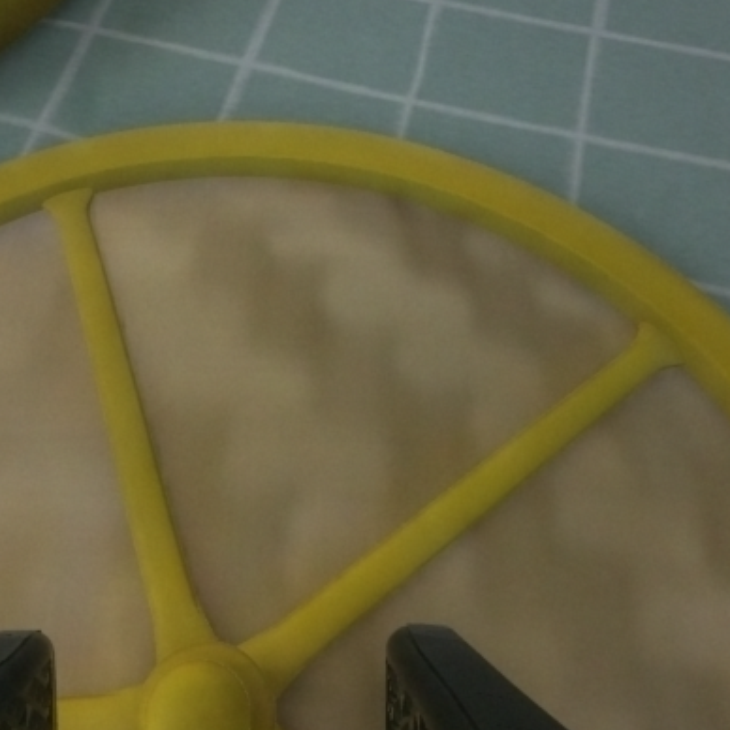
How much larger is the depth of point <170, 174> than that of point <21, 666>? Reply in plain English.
That's about 10.8 cm.
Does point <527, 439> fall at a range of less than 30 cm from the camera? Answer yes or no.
yes
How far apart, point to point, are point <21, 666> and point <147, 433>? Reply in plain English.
That's roughly 6.7 cm.
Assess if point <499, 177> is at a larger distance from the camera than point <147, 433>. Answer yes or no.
yes
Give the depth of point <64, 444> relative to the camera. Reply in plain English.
It's roughly 12.8 cm from the lens.
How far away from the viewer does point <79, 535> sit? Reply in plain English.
11.9 cm.
